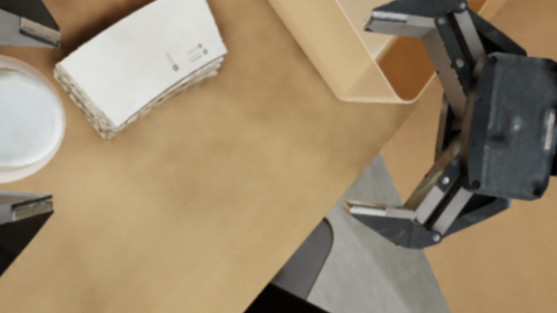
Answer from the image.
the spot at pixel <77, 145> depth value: 374 mm
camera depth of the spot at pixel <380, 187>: 1690 mm
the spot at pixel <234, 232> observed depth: 452 mm
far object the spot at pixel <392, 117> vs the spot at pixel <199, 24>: the spot at pixel <392, 117>
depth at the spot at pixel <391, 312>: 1758 mm
